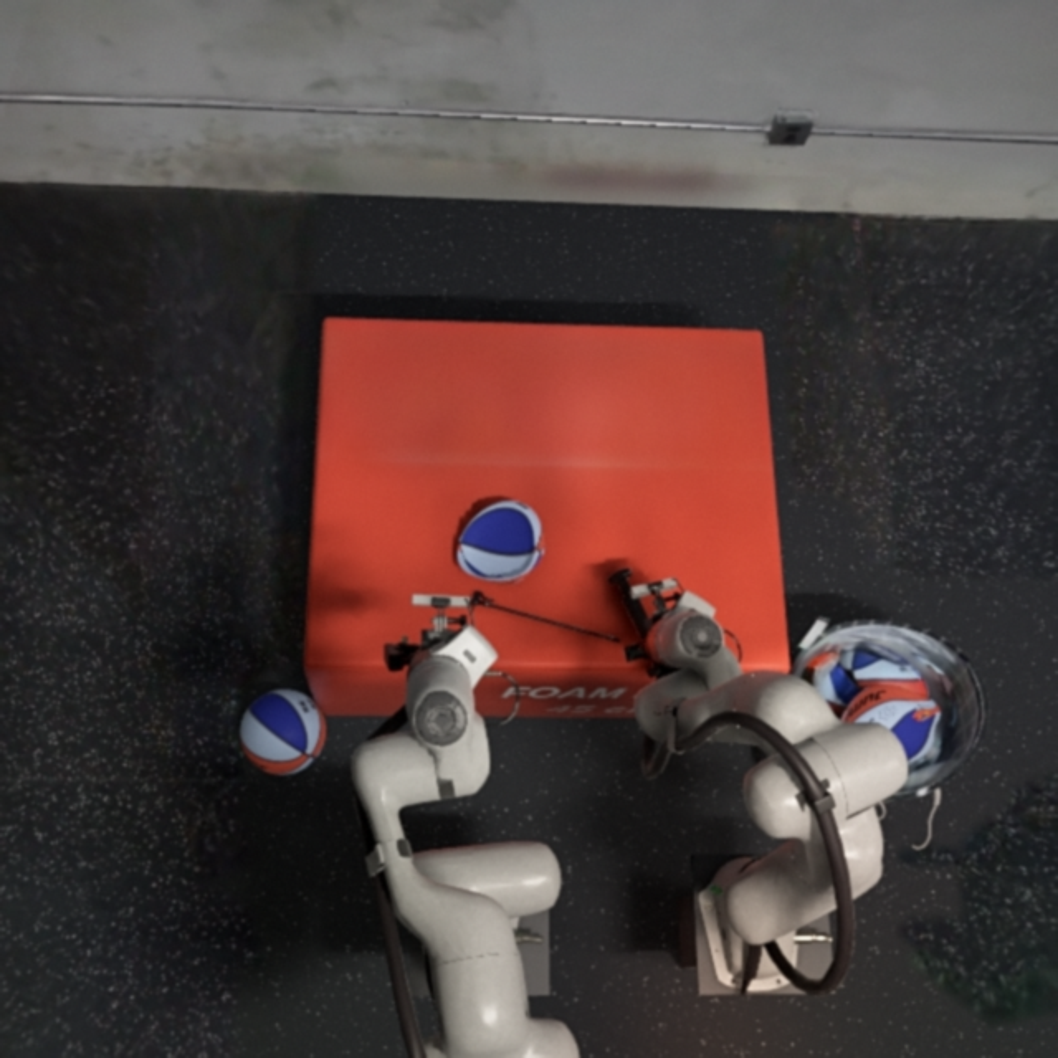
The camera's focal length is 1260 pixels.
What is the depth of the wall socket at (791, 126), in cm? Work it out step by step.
Real size ~ 9.3 cm
Edges: (772, 126), (812, 126)
Size in the image = 812 - 772 = 40 px
Distance = focal length * real size / size in the image = 1260 * 9.3 / 40 = 292.9 cm
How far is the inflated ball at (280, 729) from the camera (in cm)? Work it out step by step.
Real size ~ 17.0 cm
Edges: (253, 702), (312, 761)
Size in the image = sqrt((312 - 253)**2 + (761 - 702)**2) = 83 px
Distance = focal length * real size / size in the image = 1260 * 17.0 / 83 = 258.1 cm
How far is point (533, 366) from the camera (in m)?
2.577
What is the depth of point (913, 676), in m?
2.507
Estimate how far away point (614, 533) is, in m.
2.463
